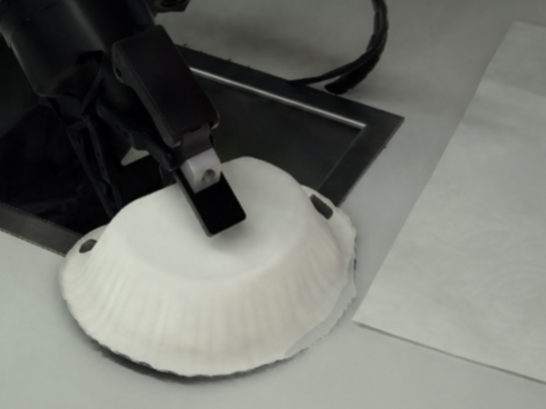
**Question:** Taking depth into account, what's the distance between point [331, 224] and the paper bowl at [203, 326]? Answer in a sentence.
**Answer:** The segment joining point [331, 224] and the paper bowl at [203, 326] has a length of 11.2 centimeters.

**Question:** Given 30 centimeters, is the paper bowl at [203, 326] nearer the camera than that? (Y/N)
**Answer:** N.

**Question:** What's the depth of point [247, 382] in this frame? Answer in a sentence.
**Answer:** The z-distance from the camera to point [247, 382] is 63.8 centimeters.

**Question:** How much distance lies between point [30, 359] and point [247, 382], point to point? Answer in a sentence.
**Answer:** The real-world distance between point [30, 359] and point [247, 382] is approximately 11.0 centimeters.

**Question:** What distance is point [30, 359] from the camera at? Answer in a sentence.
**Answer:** From the look of it, point [30, 359] is 65.2 centimeters from the camera.

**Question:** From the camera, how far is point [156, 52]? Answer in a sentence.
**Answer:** Along the camera's viewing axis, point [156, 52] is 62.9 centimeters out.

